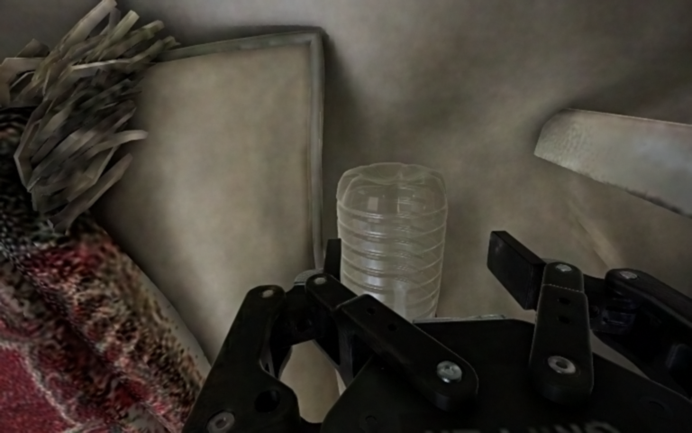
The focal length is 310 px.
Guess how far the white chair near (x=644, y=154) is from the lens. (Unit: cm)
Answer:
12.6 centimeters
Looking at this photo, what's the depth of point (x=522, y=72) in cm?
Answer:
15.5 centimeters
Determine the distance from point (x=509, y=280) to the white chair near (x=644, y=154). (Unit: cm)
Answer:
7.4 centimeters
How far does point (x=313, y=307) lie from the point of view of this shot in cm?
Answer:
11.1 centimeters
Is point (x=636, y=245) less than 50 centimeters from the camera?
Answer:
yes
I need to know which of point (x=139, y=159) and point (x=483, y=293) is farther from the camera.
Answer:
point (x=483, y=293)
